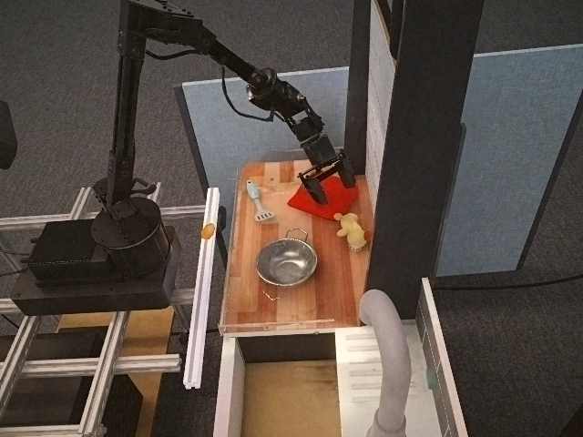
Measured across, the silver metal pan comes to 9.5 cm.
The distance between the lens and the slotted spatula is 87.0 cm.
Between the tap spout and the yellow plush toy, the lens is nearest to the tap spout.
